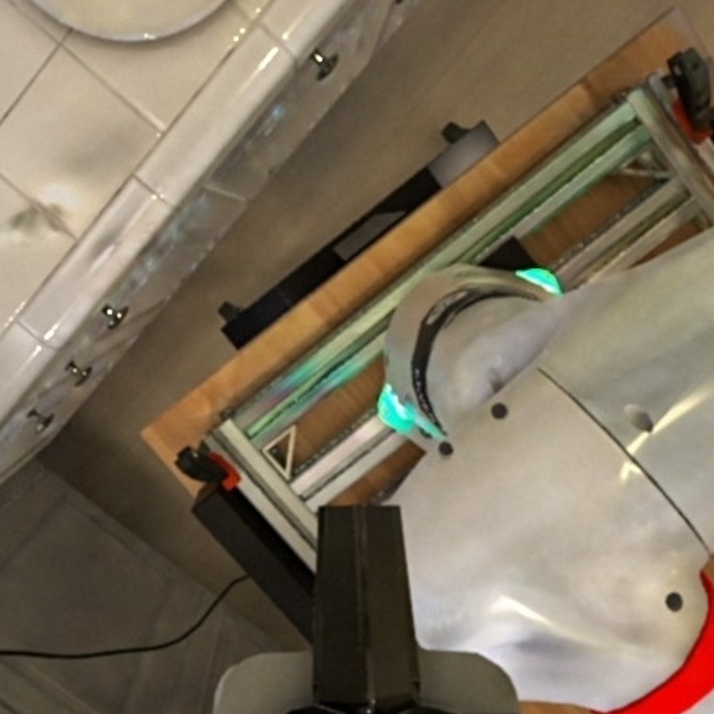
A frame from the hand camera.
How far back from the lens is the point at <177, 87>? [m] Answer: 0.633 meters
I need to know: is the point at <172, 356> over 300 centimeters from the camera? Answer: no
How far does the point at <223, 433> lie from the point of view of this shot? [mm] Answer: 693 millimeters
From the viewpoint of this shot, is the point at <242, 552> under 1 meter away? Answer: yes
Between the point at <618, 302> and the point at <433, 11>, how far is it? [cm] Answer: 134.6 centimeters
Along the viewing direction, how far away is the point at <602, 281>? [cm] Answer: 37.2 centimeters
